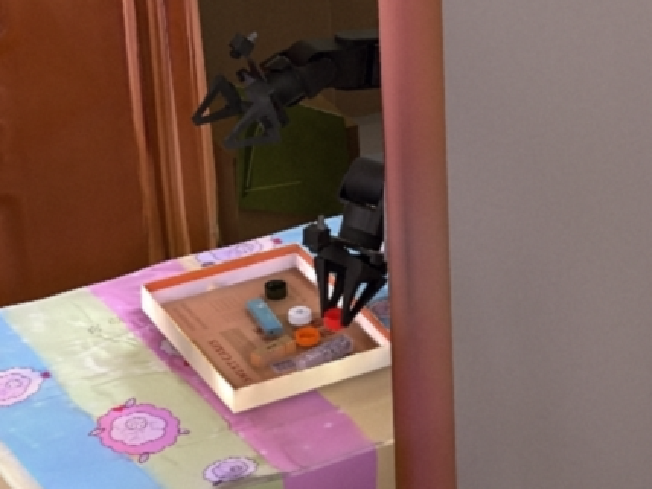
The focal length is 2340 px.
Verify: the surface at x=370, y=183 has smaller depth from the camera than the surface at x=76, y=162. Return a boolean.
True

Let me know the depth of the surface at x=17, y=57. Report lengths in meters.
3.25

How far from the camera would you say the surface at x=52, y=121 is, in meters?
3.32

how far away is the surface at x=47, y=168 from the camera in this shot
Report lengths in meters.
3.35

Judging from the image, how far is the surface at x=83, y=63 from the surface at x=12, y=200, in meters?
0.22

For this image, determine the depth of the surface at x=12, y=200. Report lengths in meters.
3.35

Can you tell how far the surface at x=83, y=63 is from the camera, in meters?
3.30

